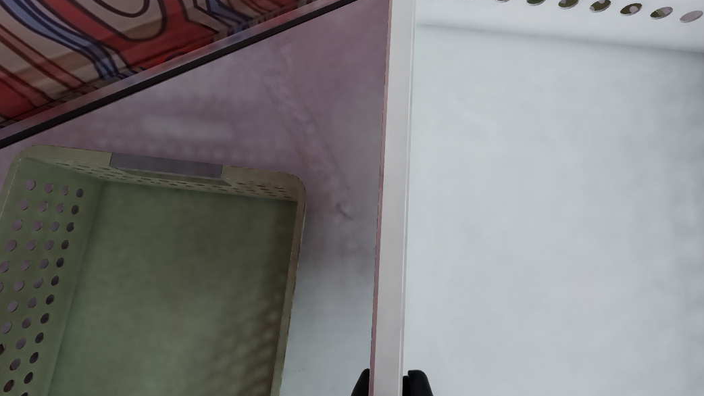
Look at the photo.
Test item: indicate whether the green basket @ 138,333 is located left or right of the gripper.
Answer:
left
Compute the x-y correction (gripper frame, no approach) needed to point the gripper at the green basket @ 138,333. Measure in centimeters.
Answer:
22.7 to the left, 16.6 down
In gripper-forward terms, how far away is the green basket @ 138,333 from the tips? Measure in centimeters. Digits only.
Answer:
16.8
